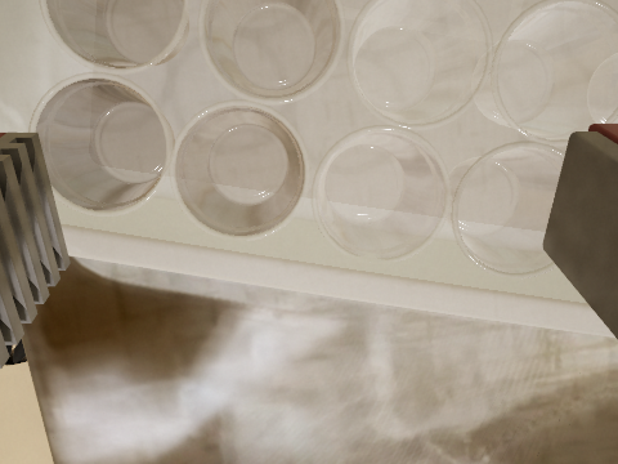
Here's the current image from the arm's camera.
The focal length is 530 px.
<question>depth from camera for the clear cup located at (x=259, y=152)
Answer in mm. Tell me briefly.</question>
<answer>Approximately 204 millimetres.</answer>
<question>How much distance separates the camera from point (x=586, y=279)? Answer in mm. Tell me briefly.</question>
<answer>That's 69 millimetres.</answer>
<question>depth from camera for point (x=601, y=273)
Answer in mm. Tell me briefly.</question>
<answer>That's 65 millimetres.</answer>
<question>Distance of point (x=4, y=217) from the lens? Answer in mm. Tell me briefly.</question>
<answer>Depth: 60 millimetres.</answer>
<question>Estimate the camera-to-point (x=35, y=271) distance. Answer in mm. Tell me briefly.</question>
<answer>67 millimetres from the camera.</answer>
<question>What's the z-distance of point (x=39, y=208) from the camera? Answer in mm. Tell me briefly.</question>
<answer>Somewhere near 68 millimetres.</answer>
